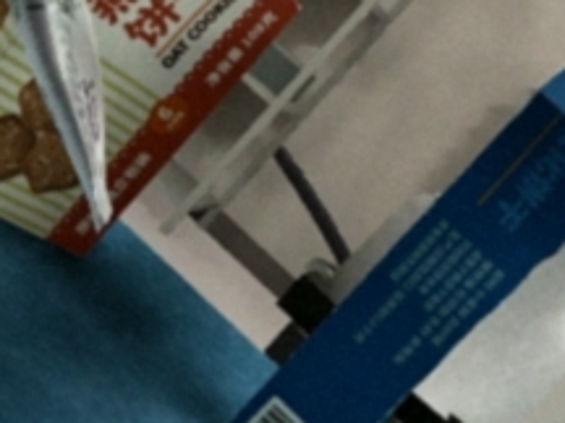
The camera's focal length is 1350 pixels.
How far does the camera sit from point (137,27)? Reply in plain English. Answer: About 552 millimetres from the camera.
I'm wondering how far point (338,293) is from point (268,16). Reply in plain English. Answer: ~297 millimetres
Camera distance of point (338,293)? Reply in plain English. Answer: Estimated at 842 millimetres.
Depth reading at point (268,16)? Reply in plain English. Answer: Its depth is about 581 millimetres.
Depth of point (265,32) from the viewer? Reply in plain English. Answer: 585 millimetres, roughly.
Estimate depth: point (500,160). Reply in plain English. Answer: 507 millimetres, roughly.
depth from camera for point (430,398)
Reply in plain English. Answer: I'd estimate 796 millimetres.
